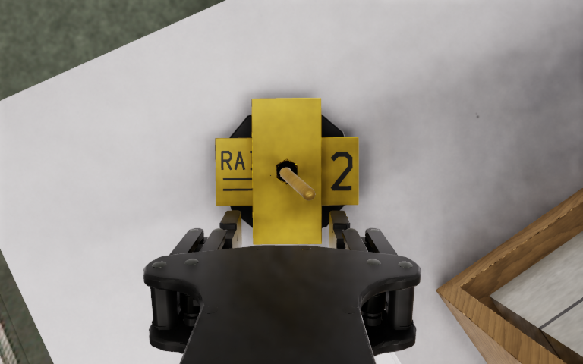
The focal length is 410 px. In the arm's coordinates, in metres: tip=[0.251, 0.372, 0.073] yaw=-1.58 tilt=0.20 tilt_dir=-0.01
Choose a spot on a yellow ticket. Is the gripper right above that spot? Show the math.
Yellow ticket: pixel (291, 135)
Where the gripper would land: (286, 226)
Offset right in the picture: about 0.003 m
Offset up in the picture: about 0.047 m
Picture right, in the arm's axes = (cos(yaw), sin(yaw)) = (cos(-1.58), sin(-1.58)) = (-0.009, -1.000)
Picture up, in the arm's axes = (-sin(yaw), cos(yaw)) = (1.000, -0.009)
Move = offset right * picture right + offset up * picture up = 0.003 * (-0.009, -1.000) + 0.047 * (1.000, -0.009) = (0.047, -0.003) m
Target = tip + move = (0.251, 0.372) + (0.047, -0.003) = (0.298, 0.369) m
Length of the move = sqrt(0.047^2 + (-0.003)^2) = 0.047 m
Lined up (within 0.02 m)? 0.047 >= 0.02, so no
